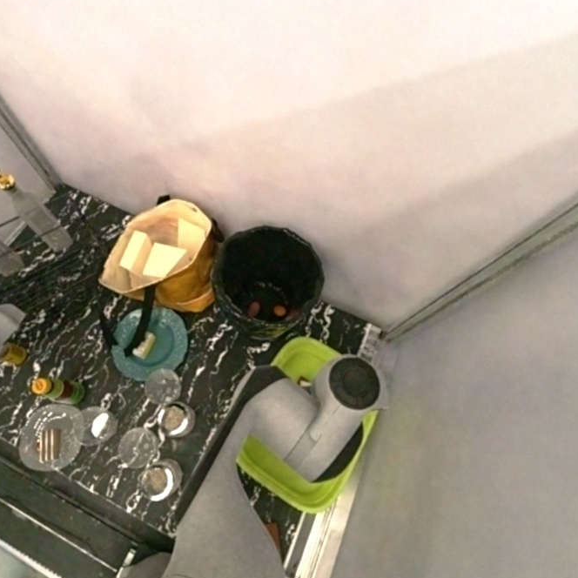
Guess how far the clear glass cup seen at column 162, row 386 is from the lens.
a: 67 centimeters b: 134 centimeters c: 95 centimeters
c
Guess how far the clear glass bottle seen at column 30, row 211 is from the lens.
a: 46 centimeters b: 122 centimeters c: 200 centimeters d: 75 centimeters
d
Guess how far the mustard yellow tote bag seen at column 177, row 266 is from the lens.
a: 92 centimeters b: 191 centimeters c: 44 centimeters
a
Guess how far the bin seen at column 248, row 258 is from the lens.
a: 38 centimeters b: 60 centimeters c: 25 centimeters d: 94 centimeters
d
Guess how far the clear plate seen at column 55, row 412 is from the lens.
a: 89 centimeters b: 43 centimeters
a
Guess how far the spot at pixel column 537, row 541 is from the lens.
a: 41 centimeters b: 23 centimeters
a
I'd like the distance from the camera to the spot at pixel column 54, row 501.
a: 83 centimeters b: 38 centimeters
a
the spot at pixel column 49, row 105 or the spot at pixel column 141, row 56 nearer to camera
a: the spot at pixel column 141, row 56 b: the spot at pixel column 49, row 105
a
